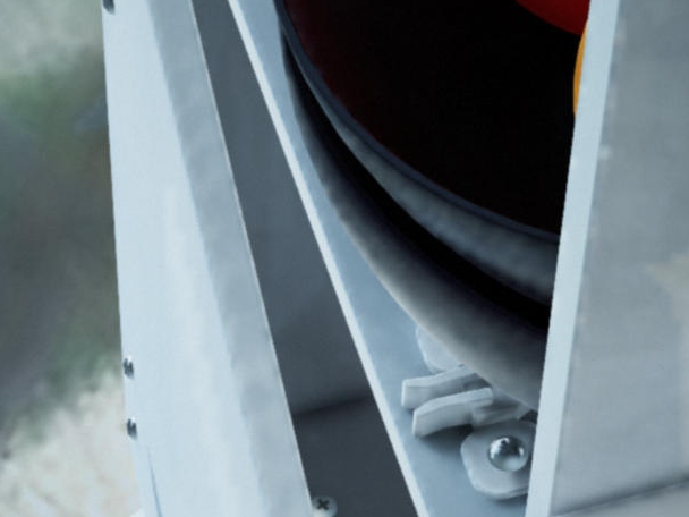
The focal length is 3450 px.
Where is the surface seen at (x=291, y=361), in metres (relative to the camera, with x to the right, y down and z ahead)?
(-0.015, 0.028, 0.956)

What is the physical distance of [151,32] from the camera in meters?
0.702

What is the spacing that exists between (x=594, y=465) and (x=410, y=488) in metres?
0.120

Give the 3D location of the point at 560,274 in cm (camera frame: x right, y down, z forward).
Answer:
(3.1, 0.2, 48.8)

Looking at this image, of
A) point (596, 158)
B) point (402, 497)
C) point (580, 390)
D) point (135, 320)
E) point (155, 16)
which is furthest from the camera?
point (402, 497)

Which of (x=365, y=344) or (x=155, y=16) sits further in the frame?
(x=155, y=16)

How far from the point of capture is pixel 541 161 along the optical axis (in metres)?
0.635

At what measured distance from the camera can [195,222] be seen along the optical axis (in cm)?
67.5

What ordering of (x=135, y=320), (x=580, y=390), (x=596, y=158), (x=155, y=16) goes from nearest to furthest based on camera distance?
1. (x=596, y=158)
2. (x=580, y=390)
3. (x=155, y=16)
4. (x=135, y=320)

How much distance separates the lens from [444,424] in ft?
2.091

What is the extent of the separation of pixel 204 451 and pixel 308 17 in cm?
16.1

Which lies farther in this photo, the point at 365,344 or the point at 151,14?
the point at 151,14

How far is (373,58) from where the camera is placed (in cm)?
62.4

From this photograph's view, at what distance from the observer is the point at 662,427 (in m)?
0.519

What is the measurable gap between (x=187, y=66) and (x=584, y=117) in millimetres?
246

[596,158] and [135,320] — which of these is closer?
[596,158]

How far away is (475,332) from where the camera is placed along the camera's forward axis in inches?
22.95

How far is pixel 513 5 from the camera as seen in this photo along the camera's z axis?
0.653 metres

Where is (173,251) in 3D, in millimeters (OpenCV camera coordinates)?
(-36, -2, 734)

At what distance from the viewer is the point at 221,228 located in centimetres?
67.0

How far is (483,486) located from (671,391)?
4.85 inches

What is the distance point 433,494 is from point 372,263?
5.2cm
